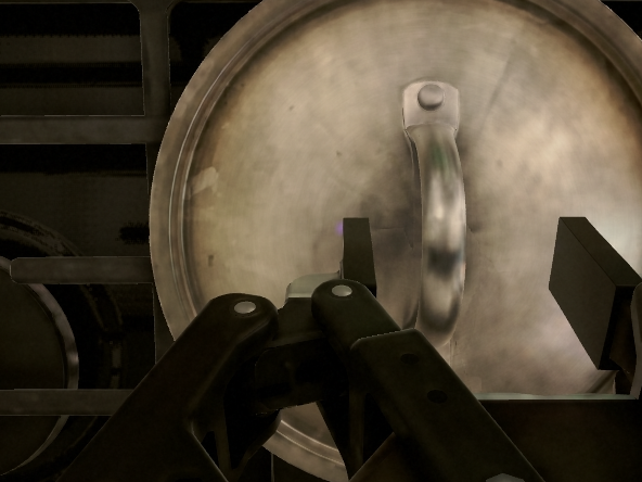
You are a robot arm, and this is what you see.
> Please report the distance between the lens and the spot at pixel (253, 160).
About 22.5cm.
> Find the depth of the spot at pixel (108, 85).
Close to 27.2cm.
> I need to know which is nearer the camera, the spot at pixel (271, 246) or the spot at pixel (86, 29).
That's the spot at pixel (271, 246).
> distance the spot at pixel (25, 263) and the spot at pixel (108, 85)
Best guess: 8.3cm.
> So how far is the spot at pixel (86, 29) from the spot at pixel (253, 160)?
roughly 9.8cm
> From the camera, how far is the spot at pixel (536, 24)?
About 22.1cm.
> Is the gap between the camera and the spot at pixel (146, 8) smaller than 31cm?
Yep
